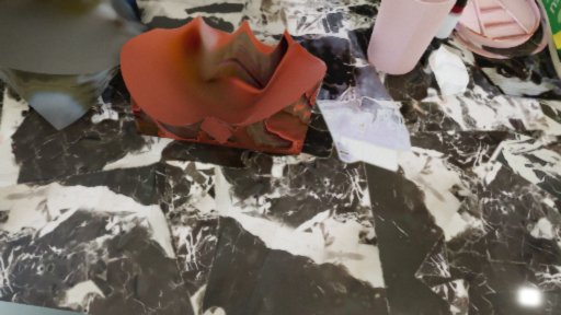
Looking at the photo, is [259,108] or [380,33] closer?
[259,108]

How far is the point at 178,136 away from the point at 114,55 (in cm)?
11.9

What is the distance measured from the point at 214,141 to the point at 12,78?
0.772 ft

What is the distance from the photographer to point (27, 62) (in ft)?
1.42

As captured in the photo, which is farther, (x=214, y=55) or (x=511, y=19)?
(x=511, y=19)

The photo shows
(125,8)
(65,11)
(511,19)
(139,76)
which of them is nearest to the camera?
(139,76)

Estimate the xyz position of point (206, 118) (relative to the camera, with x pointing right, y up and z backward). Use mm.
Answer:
(-77, 40, -411)

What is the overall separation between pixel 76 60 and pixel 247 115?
200mm

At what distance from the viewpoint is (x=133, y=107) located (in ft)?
1.46

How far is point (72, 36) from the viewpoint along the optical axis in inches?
17.95

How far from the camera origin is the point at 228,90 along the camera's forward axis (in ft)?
1.53

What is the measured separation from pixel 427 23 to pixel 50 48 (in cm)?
42.2

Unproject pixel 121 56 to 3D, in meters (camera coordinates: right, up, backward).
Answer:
(-0.176, 0.112, -0.436)

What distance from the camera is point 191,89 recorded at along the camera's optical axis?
0.46 metres

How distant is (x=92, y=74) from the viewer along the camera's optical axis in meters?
0.44

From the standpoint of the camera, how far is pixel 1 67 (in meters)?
0.44

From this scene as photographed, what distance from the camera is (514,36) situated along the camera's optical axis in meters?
0.56
